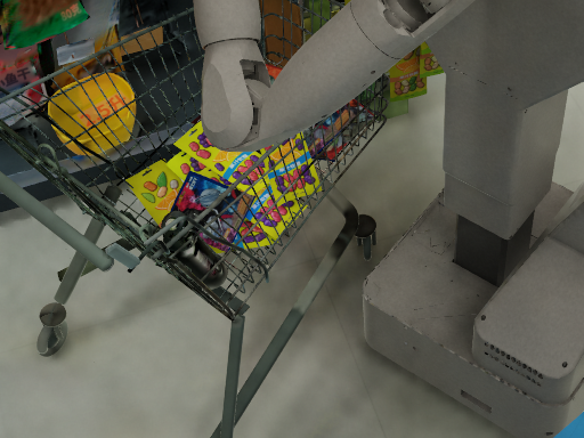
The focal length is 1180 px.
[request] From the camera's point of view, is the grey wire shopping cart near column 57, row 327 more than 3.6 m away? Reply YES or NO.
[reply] NO
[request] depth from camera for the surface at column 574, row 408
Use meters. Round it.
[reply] 2.4 m
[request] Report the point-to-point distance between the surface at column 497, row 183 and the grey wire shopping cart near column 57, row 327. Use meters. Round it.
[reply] 1.1 m
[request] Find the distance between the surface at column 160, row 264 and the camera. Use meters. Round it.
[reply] 2.3 m
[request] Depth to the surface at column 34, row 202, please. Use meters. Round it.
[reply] 1.9 m
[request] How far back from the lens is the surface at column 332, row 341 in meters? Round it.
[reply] 2.7 m
